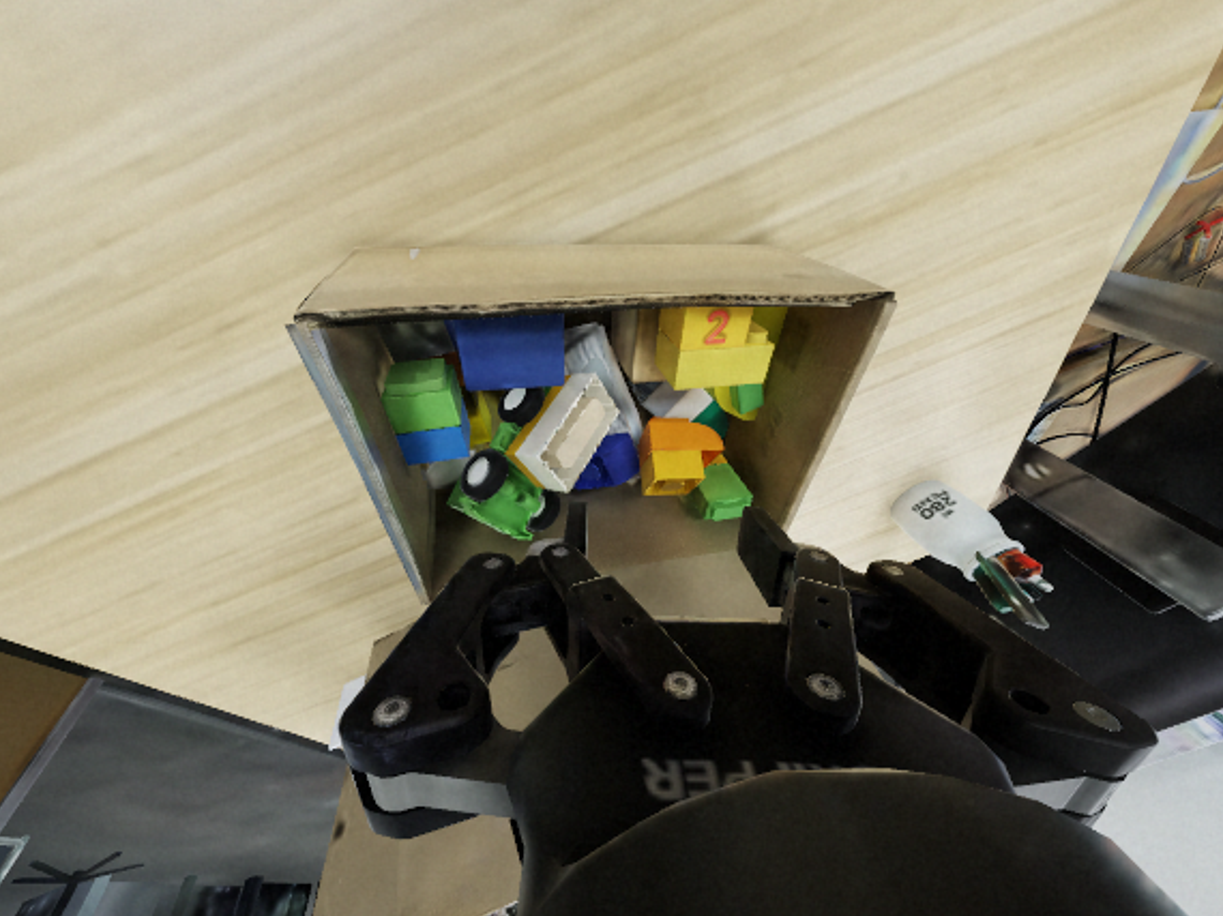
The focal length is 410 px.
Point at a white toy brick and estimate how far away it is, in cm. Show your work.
Position in the image: (584, 412)
Edge pixels: (531, 480), (601, 384)
Apparent size = sqrt((601 - 531)^2 + (480 - 384)^2) = 119 px
Real size ≈ 7.0 cm
Distance = focal length * real size / apparent size = 410 * 7.0 / 119 = 24.1 cm
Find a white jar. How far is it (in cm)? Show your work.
Position in the image: (921, 515)
Edge pixels: (935, 557), (976, 503)
Apparent size = sqrt((976 - 935)^2 + (557 - 503)^2) = 68 px
Real size ≈ 6.4 cm
Distance = focal length * real size / apparent size = 410 * 6.4 / 68 = 38.6 cm
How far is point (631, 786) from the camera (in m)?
0.061
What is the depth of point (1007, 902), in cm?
2.9
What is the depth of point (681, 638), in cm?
9.1
